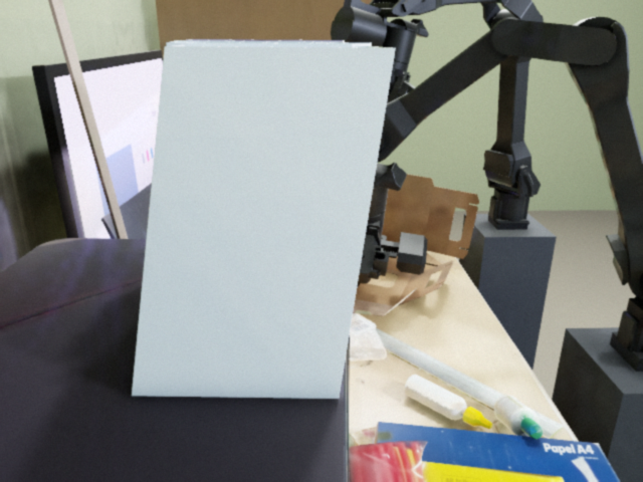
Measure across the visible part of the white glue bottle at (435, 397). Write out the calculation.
Physical size ≈ 6.6 cm
Edge pixels: (405, 383), (464, 412)
Apparent size = sqrt((464 - 405)^2 + (412 - 383)^2) = 66 px
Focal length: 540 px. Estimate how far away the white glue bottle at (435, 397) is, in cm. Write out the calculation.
Depth = focal length * physical size / apparent size = 540 * 6.6 / 66 = 54.0 cm
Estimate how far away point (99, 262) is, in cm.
53.0
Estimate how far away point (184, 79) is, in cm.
30.7
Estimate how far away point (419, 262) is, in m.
0.736
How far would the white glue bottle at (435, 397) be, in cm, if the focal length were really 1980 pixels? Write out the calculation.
Depth = focal length * physical size / apparent size = 1980 * 6.6 / 66 = 198.0 cm
